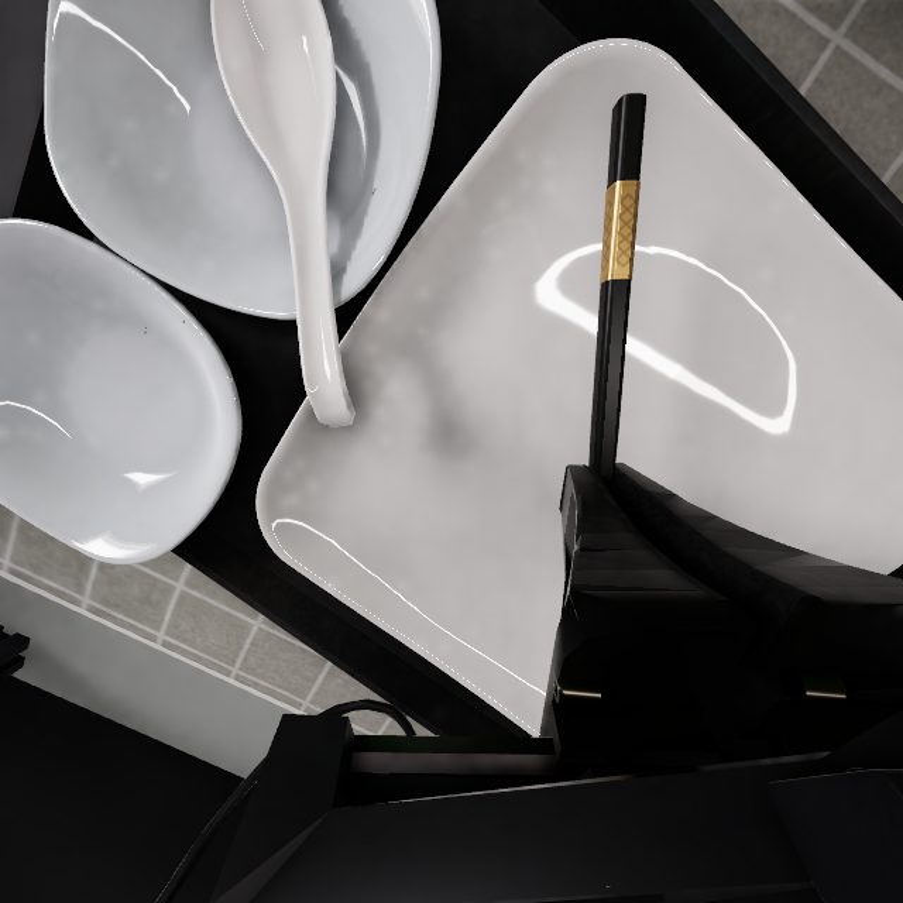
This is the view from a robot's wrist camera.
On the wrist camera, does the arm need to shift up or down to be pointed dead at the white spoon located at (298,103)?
up
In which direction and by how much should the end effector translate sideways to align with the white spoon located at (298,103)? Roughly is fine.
left by 0.11 m
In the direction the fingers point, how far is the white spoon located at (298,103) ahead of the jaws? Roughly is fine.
~0.07 m
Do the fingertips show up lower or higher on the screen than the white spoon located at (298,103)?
lower
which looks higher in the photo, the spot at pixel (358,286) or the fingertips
the spot at pixel (358,286)
